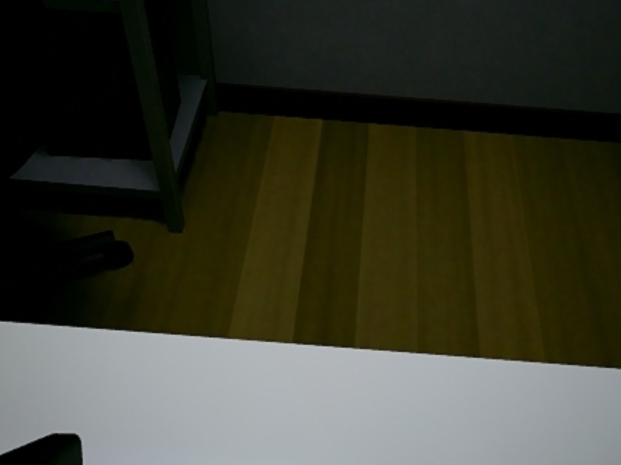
Can you tell how far the surface at (138, 286) is from the camera? Reply in plain English. -> Measured from the camera, the surface at (138, 286) is 136 cm away.
What's the camera depth reading for the surface at (364, 315)? Reply in plain English. -> The image puts the surface at (364, 315) at a depth of 132 cm.
Which object lies further away from the lens, the surface at (179, 246) or the surface at (379, 449)? Reply in plain English. -> Of the surface at (179, 246) and the surface at (379, 449), the camera is farther from the surface at (179, 246).
depth from camera for the surface at (412, 55)
Reply in plain English. -> The surface at (412, 55) has a depth from the camera of 158 cm.
Distance of the surface at (67, 187) from the lens? Reply in plain English. -> The surface at (67, 187) sits 141 cm from the camera.
